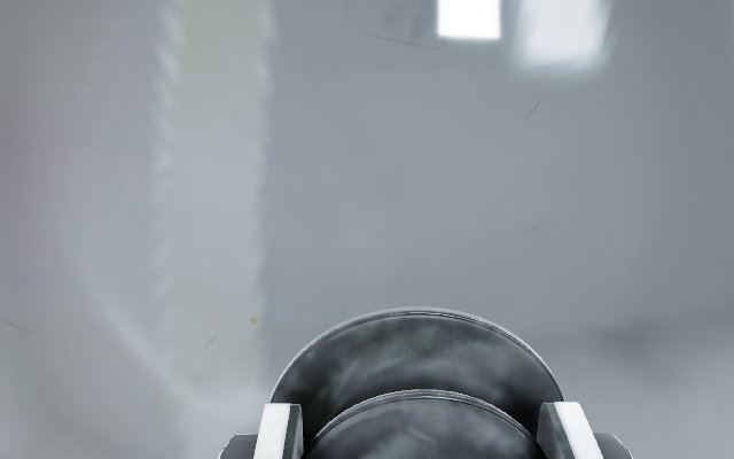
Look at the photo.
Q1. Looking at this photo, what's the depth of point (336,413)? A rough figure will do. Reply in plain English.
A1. Point (336,413) sits about 6 in away.

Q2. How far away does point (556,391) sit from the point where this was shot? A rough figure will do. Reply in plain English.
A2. 6 in.

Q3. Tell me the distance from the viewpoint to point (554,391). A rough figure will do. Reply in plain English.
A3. Roughly 6 in.

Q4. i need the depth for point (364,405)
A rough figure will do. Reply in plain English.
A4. Maybe 6 in.

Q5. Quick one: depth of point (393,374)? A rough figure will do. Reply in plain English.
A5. Point (393,374) sits about 6 in away.

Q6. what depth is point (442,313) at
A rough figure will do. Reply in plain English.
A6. 6 in from the camera.

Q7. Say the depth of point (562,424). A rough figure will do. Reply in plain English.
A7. Somewhere near 6 in.

